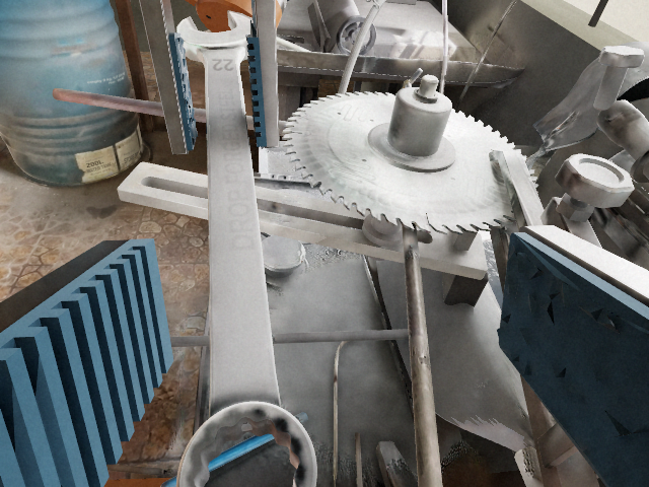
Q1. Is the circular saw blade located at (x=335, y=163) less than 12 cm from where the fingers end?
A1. no

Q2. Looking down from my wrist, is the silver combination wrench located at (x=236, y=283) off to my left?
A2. yes

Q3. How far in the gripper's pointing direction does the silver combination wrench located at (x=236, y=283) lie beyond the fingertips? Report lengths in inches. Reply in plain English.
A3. The gripper's remaining advance to be level with the silver combination wrench located at (x=236, y=283) is 2.0 in.

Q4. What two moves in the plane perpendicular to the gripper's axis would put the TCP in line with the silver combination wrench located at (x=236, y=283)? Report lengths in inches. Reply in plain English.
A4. In the end effector's frame, pointing the fingers straight at the silver combination wrench located at (x=236, y=283) calls for a shift of 1.1 in left and 0.8 in down.

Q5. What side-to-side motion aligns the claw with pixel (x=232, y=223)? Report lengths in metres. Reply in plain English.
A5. The horizontal offset in the image from the tool tip to pixel (x=232, y=223) is 0.031 m left.

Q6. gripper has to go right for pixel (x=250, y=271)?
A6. no

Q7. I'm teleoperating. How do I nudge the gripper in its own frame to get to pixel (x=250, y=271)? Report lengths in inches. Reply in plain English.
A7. The TCP reaches pixel (x=250, y=271) after a tool-frame translation of 0.9 in left, 0.7 in down and 2.2 in forward.

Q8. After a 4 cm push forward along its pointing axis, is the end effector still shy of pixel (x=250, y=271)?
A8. yes

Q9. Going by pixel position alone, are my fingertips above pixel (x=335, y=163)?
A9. No.

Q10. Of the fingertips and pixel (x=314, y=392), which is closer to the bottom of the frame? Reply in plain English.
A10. Pixel (x=314, y=392) is closer to the bottom edge than the fingertips.

